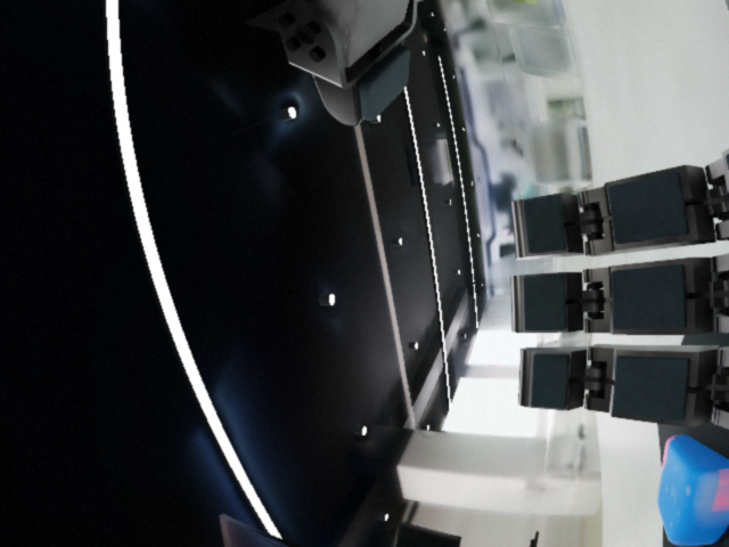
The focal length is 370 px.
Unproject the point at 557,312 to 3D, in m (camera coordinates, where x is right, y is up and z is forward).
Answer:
(0.077, -0.016, 0.134)

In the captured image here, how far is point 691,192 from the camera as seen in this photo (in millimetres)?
91

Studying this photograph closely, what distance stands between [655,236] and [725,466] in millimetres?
222

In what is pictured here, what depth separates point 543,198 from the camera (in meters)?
0.136

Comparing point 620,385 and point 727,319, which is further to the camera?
point 620,385

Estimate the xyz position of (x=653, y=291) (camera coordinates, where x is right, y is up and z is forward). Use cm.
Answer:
(10.1, -0.6, 10.4)

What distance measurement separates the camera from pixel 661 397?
3.77 inches

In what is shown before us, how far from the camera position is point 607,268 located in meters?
0.127

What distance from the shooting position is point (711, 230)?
0.090 meters

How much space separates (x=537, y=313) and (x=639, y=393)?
5.3cm

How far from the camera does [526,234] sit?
0.464 feet

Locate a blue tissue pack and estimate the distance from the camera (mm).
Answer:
(690,472), 169 mm

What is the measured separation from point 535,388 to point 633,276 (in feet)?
0.193

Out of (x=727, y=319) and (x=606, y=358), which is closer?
(x=727, y=319)

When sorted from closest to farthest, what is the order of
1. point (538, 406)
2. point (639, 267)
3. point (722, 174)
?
point (722, 174), point (639, 267), point (538, 406)

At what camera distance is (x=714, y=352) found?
8.6cm

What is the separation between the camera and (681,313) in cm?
9.3
